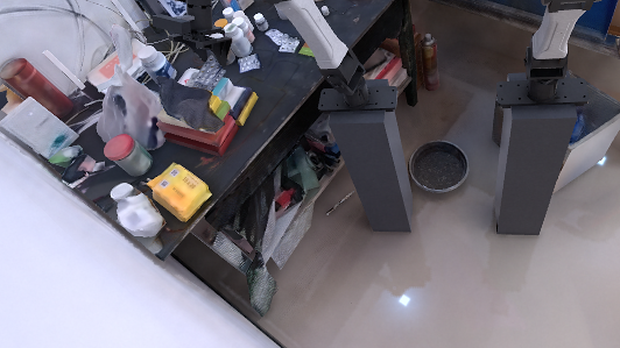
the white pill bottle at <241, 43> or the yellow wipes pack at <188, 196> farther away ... The white pill bottle.
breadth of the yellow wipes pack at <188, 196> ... 10 centimetres.
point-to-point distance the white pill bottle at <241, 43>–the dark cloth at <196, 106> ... 32 centimetres.
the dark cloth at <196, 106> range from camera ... 107 centimetres.
